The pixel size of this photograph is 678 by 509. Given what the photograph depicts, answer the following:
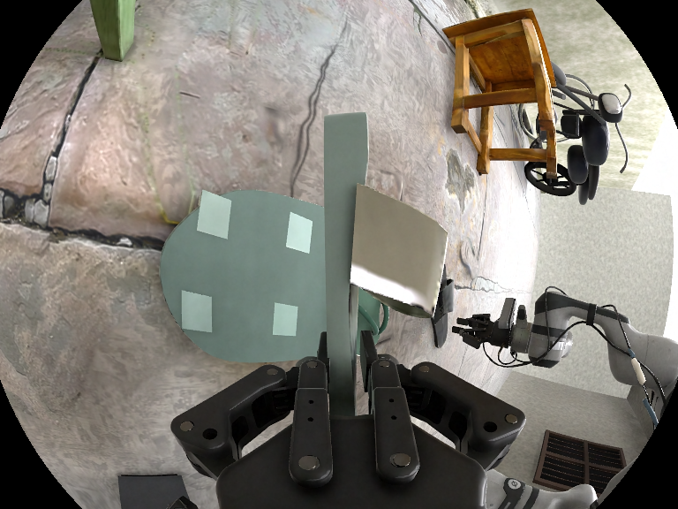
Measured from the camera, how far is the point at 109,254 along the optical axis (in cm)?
22.3

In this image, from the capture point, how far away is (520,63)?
671 millimetres

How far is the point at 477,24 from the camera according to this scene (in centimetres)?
59.2

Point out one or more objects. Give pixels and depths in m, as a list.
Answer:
- orange-brown wooden stool [504,43]: 0.618 m
- grey sandal [366,225]: 0.126 m

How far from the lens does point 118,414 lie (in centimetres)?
22.0

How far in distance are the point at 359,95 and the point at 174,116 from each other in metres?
0.373

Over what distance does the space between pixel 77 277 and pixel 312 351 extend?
38.3 centimetres

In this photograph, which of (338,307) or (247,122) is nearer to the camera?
(338,307)

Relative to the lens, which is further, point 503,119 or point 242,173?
point 503,119

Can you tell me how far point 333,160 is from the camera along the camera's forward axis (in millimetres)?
137

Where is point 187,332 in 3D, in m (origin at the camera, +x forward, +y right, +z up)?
(0.265, -0.192, -0.099)

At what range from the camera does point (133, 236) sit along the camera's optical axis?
24.5cm

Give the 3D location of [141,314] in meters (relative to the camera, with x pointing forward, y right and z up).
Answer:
(0.258, -0.269, -0.081)

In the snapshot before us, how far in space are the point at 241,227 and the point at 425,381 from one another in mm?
278

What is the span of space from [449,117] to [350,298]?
2.885ft

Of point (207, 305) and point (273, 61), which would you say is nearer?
point (207, 305)

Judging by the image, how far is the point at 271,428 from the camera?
0.407 m

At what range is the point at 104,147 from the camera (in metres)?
0.198
